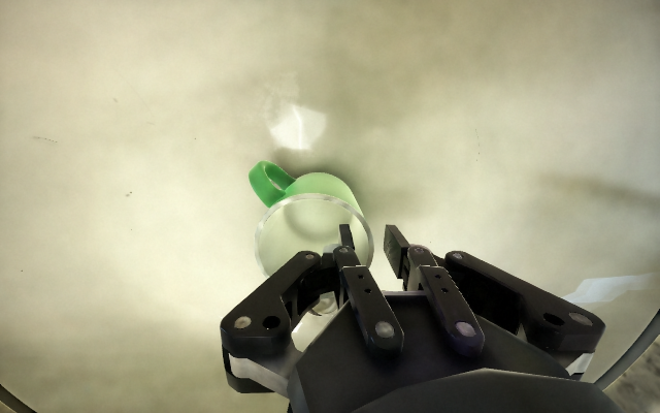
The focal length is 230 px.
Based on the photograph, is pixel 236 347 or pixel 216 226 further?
pixel 216 226

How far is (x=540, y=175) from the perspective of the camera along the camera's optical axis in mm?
181

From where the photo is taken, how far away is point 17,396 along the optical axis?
5.89 inches

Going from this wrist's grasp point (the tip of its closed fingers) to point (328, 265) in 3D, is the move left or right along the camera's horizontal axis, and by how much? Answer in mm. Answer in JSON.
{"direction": "left", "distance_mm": 28}

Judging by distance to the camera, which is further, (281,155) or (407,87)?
(281,155)

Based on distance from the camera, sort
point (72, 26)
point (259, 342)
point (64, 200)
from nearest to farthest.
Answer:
1. point (259, 342)
2. point (72, 26)
3. point (64, 200)

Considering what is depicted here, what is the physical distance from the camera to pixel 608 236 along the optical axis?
16.1cm

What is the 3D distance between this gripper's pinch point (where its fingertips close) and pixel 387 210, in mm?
68

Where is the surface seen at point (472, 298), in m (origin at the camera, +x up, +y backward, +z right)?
(-0.048, -0.121, 0.074)

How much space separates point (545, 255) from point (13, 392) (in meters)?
0.387

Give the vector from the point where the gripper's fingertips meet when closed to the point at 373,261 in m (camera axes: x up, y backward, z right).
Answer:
(-0.037, -0.076, 0.020)

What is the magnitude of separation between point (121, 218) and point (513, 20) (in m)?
0.322

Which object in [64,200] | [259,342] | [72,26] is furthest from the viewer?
[64,200]

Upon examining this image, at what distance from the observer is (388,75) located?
0.614 feet

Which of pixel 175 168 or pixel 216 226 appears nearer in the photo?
pixel 175 168

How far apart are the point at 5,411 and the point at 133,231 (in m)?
0.121

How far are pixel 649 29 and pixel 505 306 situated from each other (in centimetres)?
15.6

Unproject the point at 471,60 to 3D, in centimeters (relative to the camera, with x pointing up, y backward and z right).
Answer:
(10.5, -16.8, 10.2)

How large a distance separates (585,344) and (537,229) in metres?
0.144

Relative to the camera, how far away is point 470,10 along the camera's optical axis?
15.0 centimetres

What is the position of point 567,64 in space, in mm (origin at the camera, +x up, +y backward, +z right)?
(87, -144, 146)

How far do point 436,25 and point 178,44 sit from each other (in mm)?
181

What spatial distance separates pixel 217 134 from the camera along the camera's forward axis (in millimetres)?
204

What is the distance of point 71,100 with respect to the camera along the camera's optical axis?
157 millimetres

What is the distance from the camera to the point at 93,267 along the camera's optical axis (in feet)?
0.635

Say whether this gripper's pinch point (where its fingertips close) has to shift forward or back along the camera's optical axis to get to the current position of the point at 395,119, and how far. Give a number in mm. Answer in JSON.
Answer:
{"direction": "forward", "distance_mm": 28}

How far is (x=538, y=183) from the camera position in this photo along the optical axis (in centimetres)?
18.4
